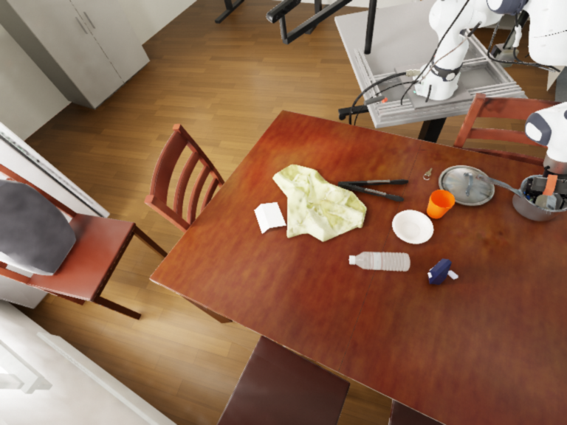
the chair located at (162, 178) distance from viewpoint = 114.5 centimetres
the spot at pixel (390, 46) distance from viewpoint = 169.7 centimetres
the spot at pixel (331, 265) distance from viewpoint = 102.9 centimetres
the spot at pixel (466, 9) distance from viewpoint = 102.7 centimetres
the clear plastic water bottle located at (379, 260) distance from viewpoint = 95.5 centimetres
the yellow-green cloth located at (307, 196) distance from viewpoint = 117.8 centimetres
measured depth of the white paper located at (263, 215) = 115.3 centimetres
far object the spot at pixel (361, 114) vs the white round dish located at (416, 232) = the spot at pixel (361, 114)
